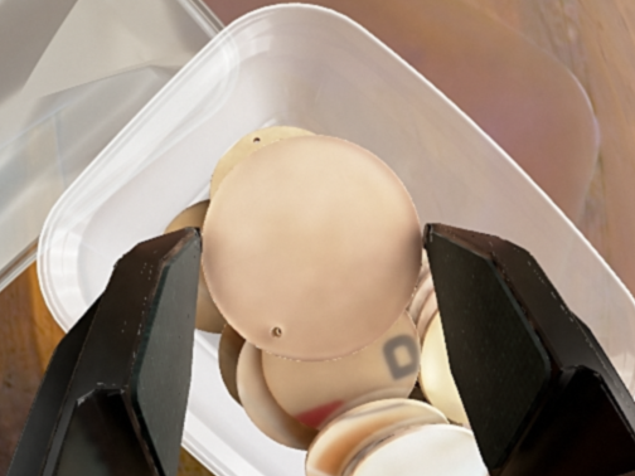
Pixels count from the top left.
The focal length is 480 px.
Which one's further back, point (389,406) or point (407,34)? Point (407,34).
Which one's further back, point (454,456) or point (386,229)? Point (454,456).
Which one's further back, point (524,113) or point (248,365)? Point (524,113).
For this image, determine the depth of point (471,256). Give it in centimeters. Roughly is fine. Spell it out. Eight centimetres.
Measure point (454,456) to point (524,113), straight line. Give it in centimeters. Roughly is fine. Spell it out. Fourteen centimetres.
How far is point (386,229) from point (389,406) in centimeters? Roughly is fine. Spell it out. Six centimetres.
